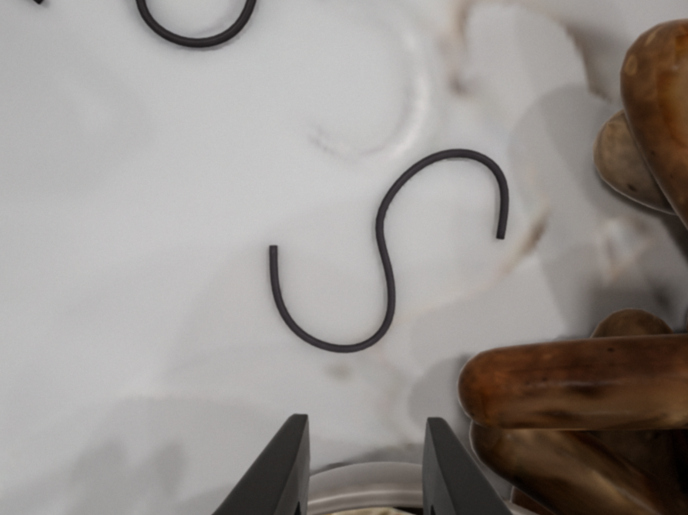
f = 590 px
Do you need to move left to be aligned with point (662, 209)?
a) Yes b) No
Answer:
b
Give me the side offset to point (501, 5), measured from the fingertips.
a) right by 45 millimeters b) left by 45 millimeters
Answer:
a
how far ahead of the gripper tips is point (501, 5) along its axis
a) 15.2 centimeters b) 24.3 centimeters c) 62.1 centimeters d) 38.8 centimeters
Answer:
a
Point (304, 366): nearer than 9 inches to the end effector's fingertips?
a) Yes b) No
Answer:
a
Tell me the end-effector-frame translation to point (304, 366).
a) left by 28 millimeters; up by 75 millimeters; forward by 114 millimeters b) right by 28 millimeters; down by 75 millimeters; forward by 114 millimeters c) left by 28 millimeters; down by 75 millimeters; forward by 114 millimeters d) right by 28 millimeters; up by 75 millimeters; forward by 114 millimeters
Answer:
c
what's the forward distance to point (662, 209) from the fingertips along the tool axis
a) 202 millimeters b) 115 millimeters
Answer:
b
